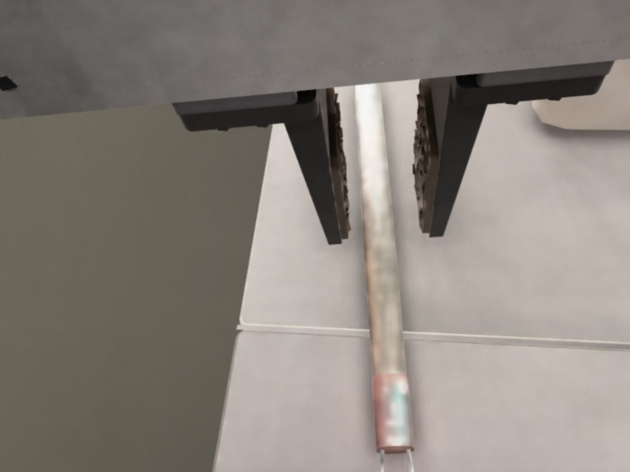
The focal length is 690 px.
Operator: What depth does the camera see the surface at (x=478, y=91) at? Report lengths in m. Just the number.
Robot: 0.128
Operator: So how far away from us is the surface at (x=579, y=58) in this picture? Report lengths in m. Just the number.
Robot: 0.115
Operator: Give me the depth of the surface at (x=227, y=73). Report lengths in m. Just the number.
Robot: 0.114
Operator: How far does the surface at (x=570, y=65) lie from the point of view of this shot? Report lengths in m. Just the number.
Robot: 0.122
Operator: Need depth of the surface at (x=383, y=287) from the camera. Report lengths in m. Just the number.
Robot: 0.205
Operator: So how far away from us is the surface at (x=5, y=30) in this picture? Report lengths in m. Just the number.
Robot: 0.102
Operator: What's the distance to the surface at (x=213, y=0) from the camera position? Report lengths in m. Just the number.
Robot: 0.099
